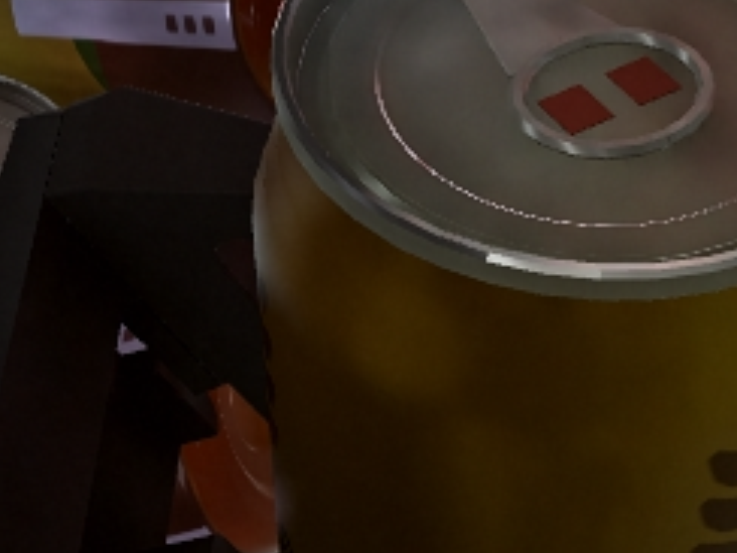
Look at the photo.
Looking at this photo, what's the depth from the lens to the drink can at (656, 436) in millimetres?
about 161 millimetres
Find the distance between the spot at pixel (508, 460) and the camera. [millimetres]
about 164 millimetres
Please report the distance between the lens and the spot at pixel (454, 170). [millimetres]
about 164 millimetres
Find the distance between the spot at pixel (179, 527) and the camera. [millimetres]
about 409 millimetres
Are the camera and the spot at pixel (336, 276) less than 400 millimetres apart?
yes
